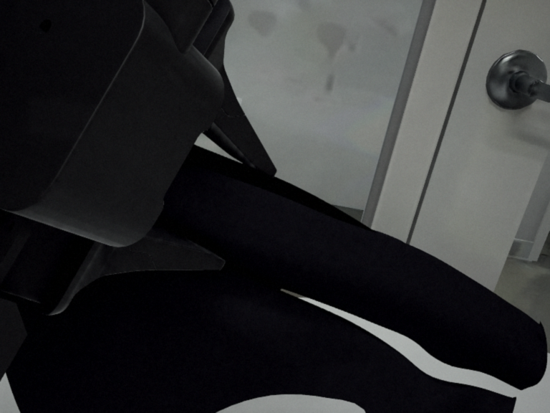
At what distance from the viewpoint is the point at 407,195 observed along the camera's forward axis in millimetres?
907

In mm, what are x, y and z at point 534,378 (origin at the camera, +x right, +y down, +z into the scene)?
(122, 81, 270)

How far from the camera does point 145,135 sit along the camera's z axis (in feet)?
0.374

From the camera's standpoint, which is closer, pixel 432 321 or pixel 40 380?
pixel 432 321

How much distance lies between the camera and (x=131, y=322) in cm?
27.4

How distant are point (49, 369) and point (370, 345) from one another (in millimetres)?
162

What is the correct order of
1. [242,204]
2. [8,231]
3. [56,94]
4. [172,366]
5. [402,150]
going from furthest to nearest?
[402,150] > [172,366] > [242,204] > [8,231] > [56,94]

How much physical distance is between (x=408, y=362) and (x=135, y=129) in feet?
0.685

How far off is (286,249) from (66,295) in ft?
0.290

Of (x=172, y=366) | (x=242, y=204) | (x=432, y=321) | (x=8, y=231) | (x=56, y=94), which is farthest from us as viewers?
(x=172, y=366)

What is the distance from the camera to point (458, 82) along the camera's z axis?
849 millimetres

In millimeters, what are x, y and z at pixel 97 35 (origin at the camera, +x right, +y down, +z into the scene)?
(-33, -32, 107)

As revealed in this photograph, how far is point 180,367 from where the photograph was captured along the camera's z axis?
28.0 cm

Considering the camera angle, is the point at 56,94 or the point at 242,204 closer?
the point at 56,94

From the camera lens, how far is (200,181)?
220 millimetres

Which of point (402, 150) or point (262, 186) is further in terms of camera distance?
point (402, 150)

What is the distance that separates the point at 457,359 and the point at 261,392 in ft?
0.320

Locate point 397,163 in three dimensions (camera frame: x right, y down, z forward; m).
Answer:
(0.189, -0.066, 0.887)

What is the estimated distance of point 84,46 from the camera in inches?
4.24

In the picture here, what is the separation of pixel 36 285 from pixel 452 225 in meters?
0.834

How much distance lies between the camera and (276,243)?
0.226 meters

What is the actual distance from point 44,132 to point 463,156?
847 mm

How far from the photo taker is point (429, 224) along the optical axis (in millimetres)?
926
